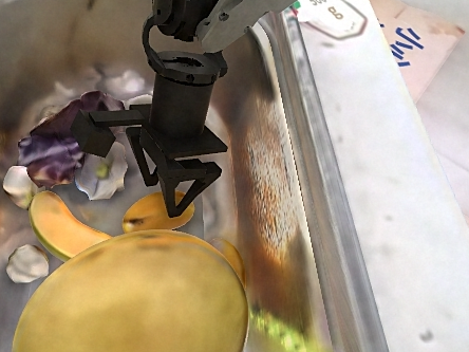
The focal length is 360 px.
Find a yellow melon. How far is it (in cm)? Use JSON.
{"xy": [135, 295], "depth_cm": 26.8}
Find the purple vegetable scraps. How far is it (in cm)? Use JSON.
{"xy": [51, 152], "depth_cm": 45.1}
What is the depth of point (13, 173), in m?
0.43
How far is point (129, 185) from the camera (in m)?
0.48
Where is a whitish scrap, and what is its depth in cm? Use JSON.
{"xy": [30, 269], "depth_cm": 39.0}
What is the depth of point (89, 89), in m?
0.51
